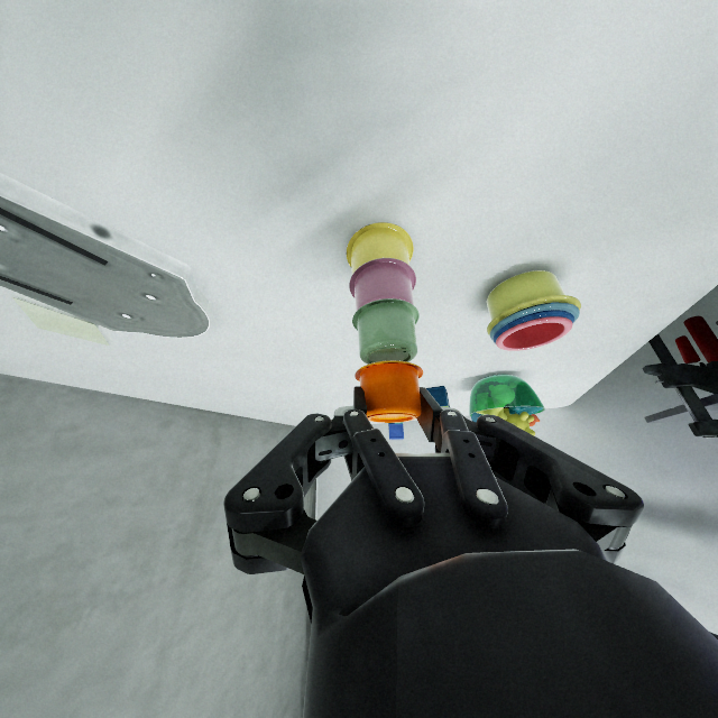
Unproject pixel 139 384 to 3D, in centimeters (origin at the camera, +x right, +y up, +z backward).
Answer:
(-56.9, -6.6, -59.2)

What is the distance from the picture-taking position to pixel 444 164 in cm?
15.8

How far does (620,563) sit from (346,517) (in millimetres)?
1136

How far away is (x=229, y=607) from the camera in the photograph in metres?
0.82

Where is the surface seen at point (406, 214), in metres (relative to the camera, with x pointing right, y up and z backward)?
(0.040, 0.120, -0.190)

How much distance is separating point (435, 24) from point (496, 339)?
240 mm

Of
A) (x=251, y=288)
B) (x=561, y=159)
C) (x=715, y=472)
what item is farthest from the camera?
(x=715, y=472)

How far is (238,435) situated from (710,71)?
1207 millimetres

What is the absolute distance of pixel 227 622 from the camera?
80.2 centimetres

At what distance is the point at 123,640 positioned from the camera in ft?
1.95

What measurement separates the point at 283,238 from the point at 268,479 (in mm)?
205

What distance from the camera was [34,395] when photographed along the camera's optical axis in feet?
1.81

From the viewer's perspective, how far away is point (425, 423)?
14.5cm

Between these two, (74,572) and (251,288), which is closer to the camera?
(251,288)

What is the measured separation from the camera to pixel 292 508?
6.9 cm

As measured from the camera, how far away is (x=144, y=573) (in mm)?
651

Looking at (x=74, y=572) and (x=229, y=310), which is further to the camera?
(x=74, y=572)
